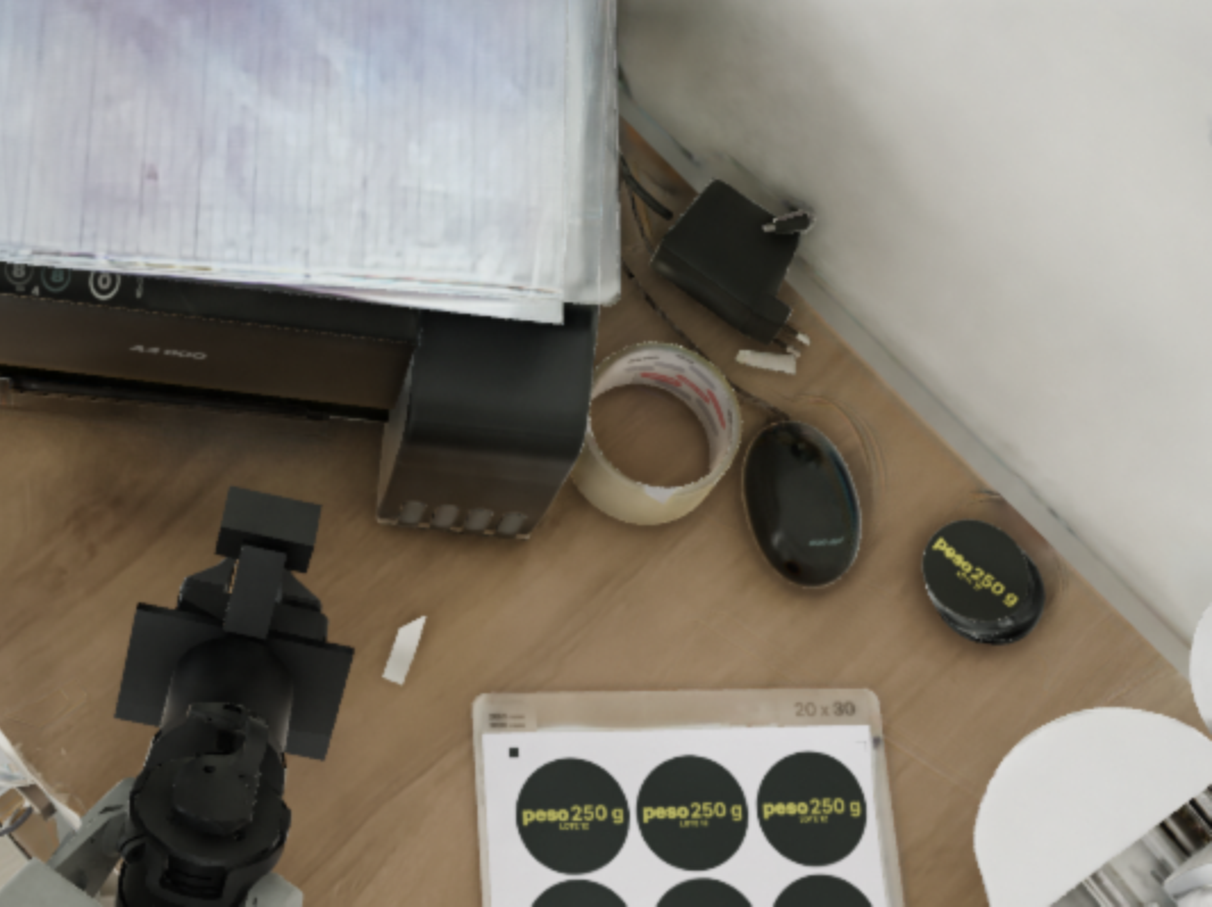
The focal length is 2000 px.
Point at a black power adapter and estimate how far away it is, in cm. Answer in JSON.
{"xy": [708, 248], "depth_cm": 113.9}
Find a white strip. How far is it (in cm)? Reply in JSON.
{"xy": [410, 630], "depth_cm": 106.5}
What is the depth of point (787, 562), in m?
1.097
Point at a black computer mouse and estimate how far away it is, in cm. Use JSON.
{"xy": [801, 478], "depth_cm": 110.0}
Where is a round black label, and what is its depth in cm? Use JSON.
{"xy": [958, 555], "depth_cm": 111.4}
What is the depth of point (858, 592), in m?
1.116
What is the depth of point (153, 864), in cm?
79.7
